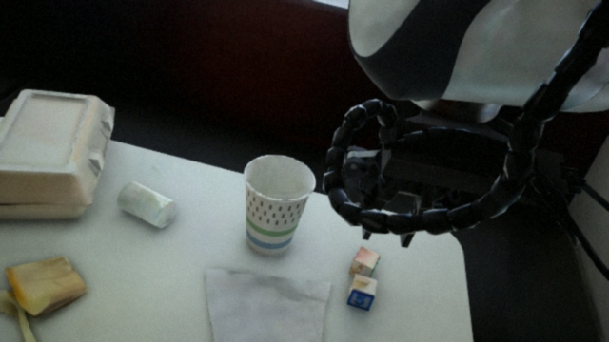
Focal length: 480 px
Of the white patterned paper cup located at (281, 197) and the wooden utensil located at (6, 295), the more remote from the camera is the white patterned paper cup.
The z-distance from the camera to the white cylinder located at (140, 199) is 61.9 centimetres.
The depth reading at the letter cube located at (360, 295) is 57.6 centimetres.
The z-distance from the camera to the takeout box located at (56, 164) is 58.8 centimetres.
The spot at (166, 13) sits 118.9 centimetres from the camera.
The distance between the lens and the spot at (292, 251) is 64.5 centimetres.
